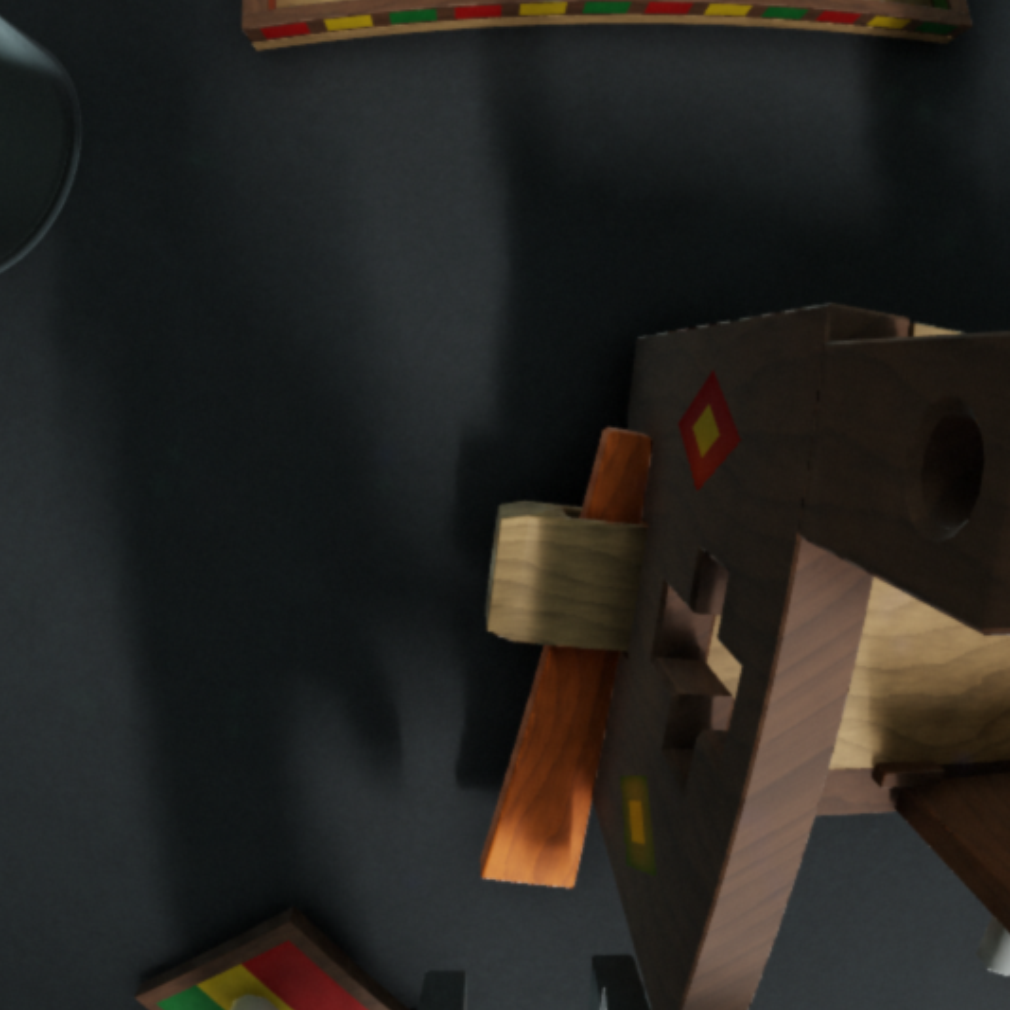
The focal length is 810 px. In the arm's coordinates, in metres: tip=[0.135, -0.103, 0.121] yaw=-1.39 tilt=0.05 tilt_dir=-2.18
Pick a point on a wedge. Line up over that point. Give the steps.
Wedge: pixel (534, 802)
Spot straight below the gripper: (512, 831)
Gap right in the picture ≈ 0.003 m
Gap up in the picture ≈ 0.025 m
Picture right, in the arm's axes = (cos(yaw), sin(yaw)) = (cos(-1.39), sin(-1.39)) = (0.180, -0.984)
Picture up, in the arm's axes = (-sin(yaw), cos(yaw)) = (0.984, 0.180)
Move = gap right × picture right + gap up × picture up = 0.003 × (0.180, -0.984) + 0.025 × (0.984, 0.180) = (0.025, 0.002) m
Target = tip + move = (0.135, -0.103) + (0.025, 0.002) = (0.160, -0.101) m
Distance to move = √(0.025² + 0.002²) = 0.025 m
Lined up before moving (within 0.02 m)? 0.025 ≥ 0.02, so no
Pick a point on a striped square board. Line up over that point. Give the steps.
Striped square board: pixel (271, 1009)
Spot straight below the gripper: (512, 831)
Gap right in the picture ≈ -0.065 m
Gap up in the picture ≈ -0.057 m
Picture right, in the arm's axes = (cos(yaw), sin(yaw)) = (cos(-1.39), sin(-1.39)) = (0.180, -0.984)
Picture up, in the arm's axes = (-sin(yaw), cos(yaw)) = (0.984, 0.180)
Move = gap right × picture right + gap up × picture up = -0.065 × (0.180, -0.984) + (-0.057) × (0.984, 0.180) = (-0.068, 0.054) m
Target = tip + move = (0.135, -0.103) + (-0.068, 0.054) = (0.067, -0.049) m
Distance to move = √((-0.068)² + 0.054²) = 0.087 m
Lined up before moving (within 0.02 m)? 0.087 ≥ 0.02, so no
